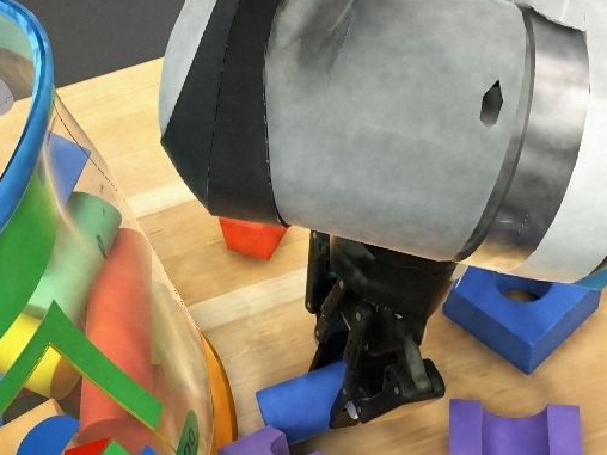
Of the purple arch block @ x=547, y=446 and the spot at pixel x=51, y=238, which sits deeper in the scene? The purple arch block @ x=547, y=446
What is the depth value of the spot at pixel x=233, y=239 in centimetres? 67.5 cm
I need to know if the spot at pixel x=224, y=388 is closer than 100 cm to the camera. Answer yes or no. Yes
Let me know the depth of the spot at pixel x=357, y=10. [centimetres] 27.4 cm
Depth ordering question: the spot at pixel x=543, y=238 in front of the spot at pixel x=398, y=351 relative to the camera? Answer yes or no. Yes
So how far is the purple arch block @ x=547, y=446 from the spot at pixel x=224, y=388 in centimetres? 21.2 cm
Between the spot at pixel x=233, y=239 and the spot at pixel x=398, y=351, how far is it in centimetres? 22.7 cm
